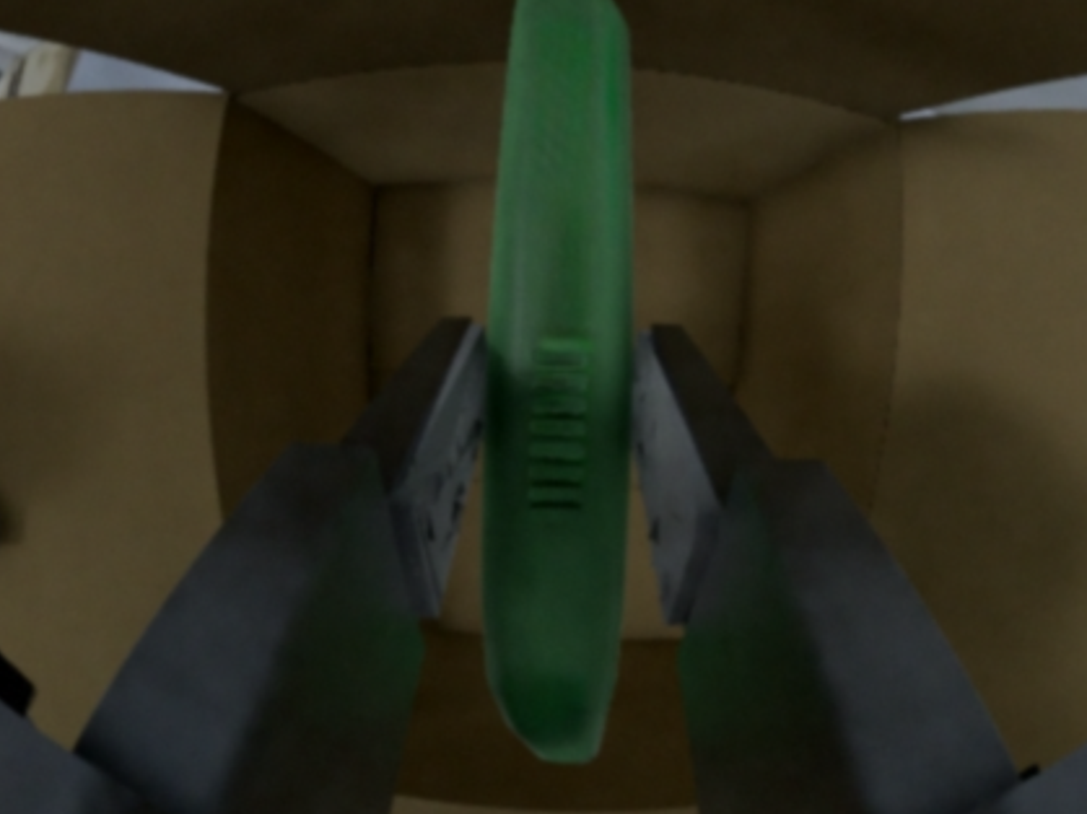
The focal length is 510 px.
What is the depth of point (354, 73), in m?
0.126
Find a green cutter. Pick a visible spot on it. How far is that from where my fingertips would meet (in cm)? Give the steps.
Where the fingertips would meet: pixel (559, 372), depth ≈ 7.3 cm
Green cutter: pixel (564, 268), depth ≈ 6.2 cm
Ahead = object depth − fingertip depth = 6.2 − 7.3 = -1.1 cm
Right of the fingertips ≈ 0.1 cm
Down from the fingertips ≈ -1.2 cm
Straight-line distance = √(ahead² + right² + down²) = √((-1.1)² + 0.1² + (-1.2)²) = 1.6 cm
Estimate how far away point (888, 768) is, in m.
0.014
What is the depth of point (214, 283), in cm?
13.9
